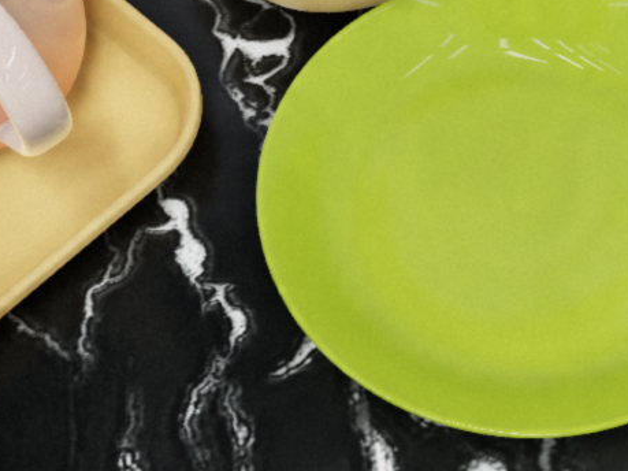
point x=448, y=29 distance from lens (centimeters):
39.2
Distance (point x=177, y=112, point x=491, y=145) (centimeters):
9.8
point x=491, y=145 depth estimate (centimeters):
37.7
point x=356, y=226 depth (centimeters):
36.9
